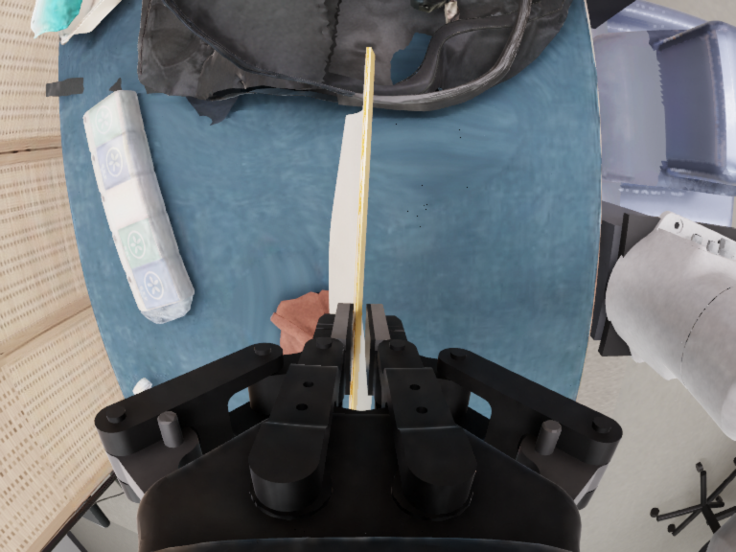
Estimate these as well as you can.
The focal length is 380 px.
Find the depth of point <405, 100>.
About 312mm.
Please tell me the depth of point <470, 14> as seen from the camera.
Depth: 296mm.
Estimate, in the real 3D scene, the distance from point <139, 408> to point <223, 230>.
Somewhere around 373mm.
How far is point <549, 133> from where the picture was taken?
331mm or so.
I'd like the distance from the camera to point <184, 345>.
482mm from the camera.
